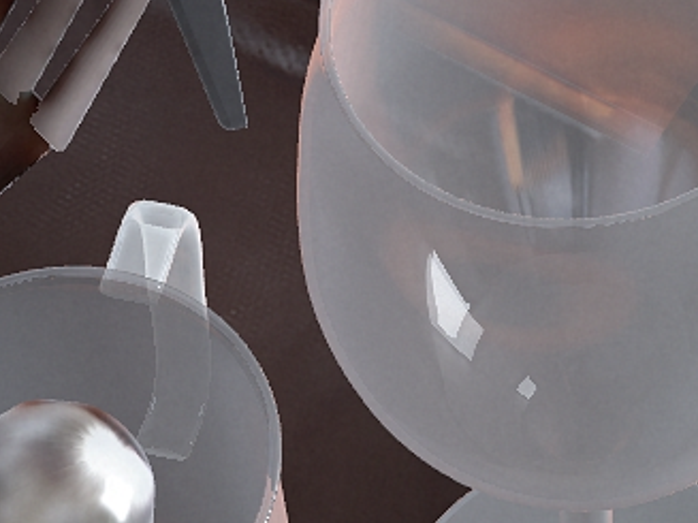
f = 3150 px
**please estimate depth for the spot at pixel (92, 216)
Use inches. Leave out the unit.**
24.6

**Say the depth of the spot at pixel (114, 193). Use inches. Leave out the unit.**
24.7

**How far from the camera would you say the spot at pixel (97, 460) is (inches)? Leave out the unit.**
14.7

